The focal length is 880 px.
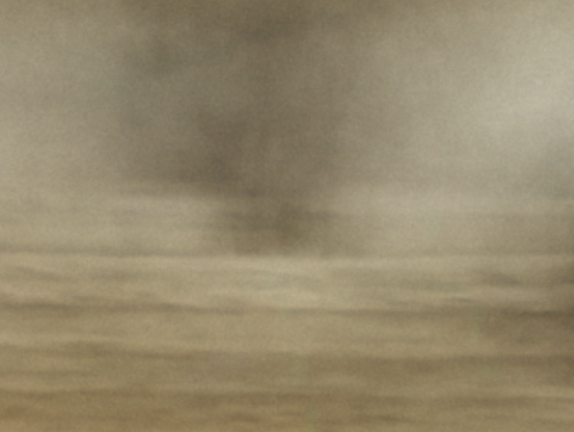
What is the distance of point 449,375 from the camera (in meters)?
0.148

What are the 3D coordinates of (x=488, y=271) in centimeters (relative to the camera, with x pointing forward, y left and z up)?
(13.9, -3.2, -0.9)

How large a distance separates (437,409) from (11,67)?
0.289ft

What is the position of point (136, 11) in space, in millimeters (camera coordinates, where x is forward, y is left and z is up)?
(121, 21, 28)

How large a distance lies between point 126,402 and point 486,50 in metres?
0.082

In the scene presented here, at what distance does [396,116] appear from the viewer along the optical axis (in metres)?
0.128

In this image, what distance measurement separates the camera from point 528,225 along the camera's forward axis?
136mm

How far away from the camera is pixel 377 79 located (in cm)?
12.6

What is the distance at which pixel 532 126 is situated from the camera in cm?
12.9

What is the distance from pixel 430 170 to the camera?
0.132m

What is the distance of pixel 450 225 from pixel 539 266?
0.016 metres

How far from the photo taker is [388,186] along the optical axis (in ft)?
0.436

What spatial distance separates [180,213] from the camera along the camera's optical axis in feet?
0.442

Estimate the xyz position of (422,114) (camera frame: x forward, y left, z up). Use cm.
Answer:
(12.8, -2.0, 1.5)

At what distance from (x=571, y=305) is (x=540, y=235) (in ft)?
0.046

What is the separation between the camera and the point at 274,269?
139mm
